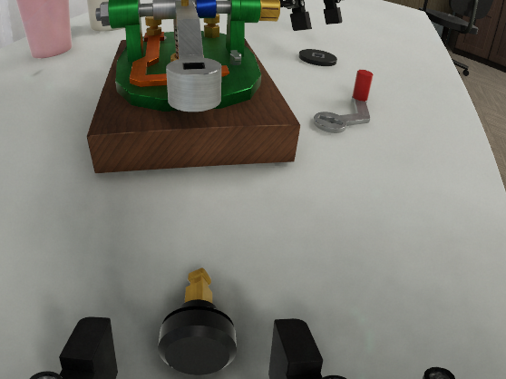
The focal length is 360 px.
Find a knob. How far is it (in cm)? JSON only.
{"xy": [182, 341], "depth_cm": 10.5}
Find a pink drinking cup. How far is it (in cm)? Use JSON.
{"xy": [38, 0], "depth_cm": 32.5}
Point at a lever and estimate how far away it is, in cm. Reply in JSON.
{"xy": [192, 72], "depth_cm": 14.2}
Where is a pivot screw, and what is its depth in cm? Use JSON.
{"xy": [268, 4], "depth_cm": 23.1}
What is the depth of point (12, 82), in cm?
32.5
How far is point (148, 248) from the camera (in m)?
0.164
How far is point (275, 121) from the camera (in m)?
0.197
